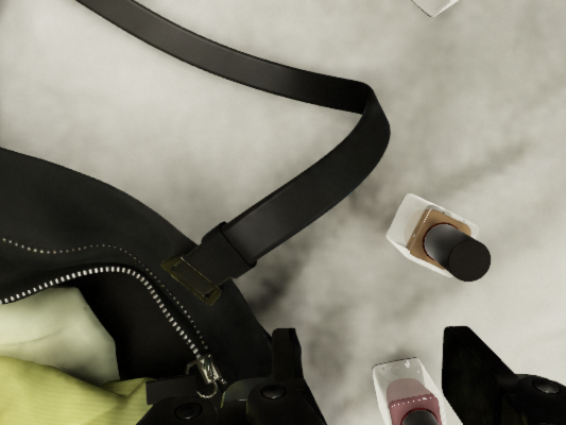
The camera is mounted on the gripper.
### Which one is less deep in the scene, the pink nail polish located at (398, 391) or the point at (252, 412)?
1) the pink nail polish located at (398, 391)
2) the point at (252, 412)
2) the point at (252, 412)

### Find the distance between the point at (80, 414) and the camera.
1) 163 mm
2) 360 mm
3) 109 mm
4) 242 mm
4) 242 mm

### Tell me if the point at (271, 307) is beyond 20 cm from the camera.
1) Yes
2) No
1) Yes

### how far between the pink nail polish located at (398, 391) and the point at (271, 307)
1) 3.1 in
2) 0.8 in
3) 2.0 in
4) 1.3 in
1) 3.1 in

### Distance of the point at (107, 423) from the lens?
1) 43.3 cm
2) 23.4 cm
2) 23.4 cm

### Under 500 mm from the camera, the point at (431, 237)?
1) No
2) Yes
2) Yes

